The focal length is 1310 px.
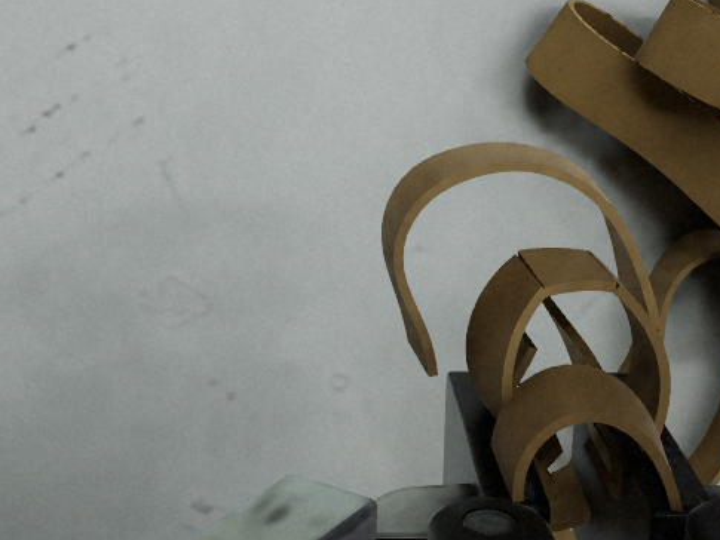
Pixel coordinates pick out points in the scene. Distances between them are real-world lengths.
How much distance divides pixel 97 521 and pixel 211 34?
0.320 feet

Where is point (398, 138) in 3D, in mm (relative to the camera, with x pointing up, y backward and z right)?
(23, -233, 7)

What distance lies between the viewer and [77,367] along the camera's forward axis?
24.4cm

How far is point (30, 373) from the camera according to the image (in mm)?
244

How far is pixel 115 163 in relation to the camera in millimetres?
232

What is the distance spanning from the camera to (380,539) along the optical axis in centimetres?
13.4

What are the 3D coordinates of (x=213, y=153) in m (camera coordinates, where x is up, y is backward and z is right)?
(0.021, -0.232, -0.026)

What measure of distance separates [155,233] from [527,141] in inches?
2.72

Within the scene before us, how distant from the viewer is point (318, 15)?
0.225 metres

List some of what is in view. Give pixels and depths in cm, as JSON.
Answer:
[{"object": "brown band", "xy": [452, 160], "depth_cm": 15.5}, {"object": "brown rubber bands", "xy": [489, 325], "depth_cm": 14.8}]

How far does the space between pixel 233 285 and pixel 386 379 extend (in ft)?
0.112

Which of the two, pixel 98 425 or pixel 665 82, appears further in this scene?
pixel 98 425

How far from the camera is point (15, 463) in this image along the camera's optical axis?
25.0 cm

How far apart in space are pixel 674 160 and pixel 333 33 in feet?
0.203

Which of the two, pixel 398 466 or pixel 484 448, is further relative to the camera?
pixel 398 466

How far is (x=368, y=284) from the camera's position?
0.241 meters

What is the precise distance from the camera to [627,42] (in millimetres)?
224
